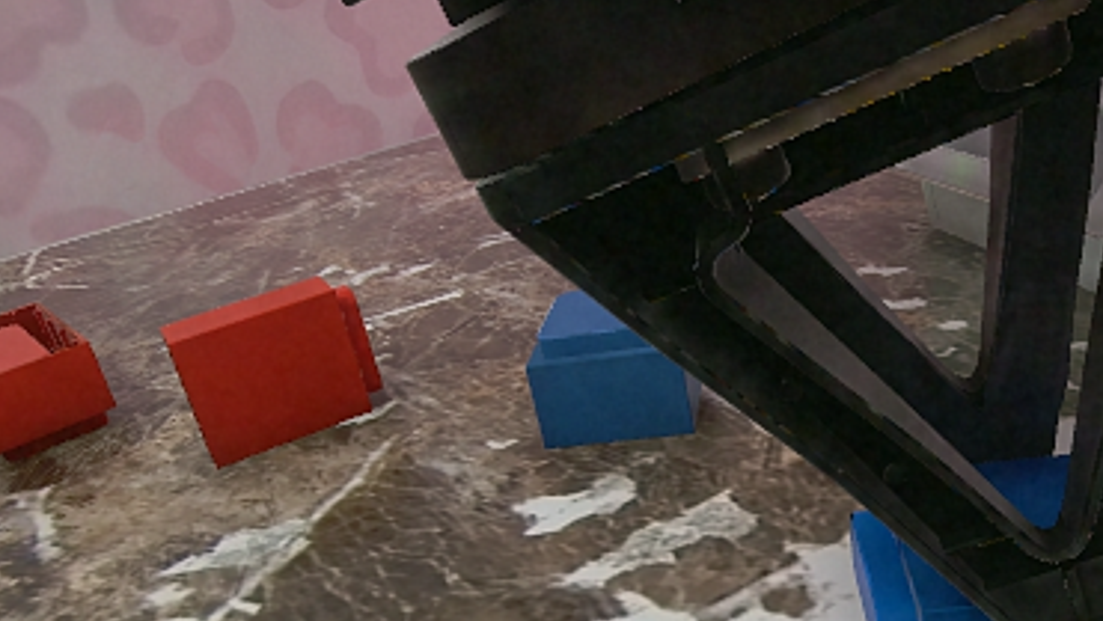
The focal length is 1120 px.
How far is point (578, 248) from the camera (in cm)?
9.0
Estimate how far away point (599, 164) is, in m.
0.082
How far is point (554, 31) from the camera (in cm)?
7.9
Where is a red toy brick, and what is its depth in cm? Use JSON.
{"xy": [277, 378], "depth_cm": 25.8}
